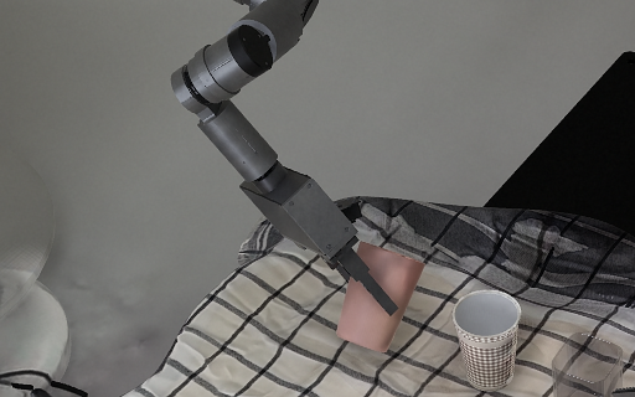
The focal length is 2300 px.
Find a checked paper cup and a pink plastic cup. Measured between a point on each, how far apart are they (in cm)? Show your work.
Checked paper cup: pixel (486, 324), depth ≈ 247.4 cm
Pink plastic cup: pixel (370, 316), depth ≈ 245.3 cm
Difference in the image plane ≈ 12.6 cm
Depth difference = 247.4 − 245.3 = 2.1 cm
Distance = √(difference in the image plane² + depth difference²) = √(12.6² + 2.1²) = 12.8 cm
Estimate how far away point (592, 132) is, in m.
3.025
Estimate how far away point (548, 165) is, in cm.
298.3
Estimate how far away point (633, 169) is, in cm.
296.2
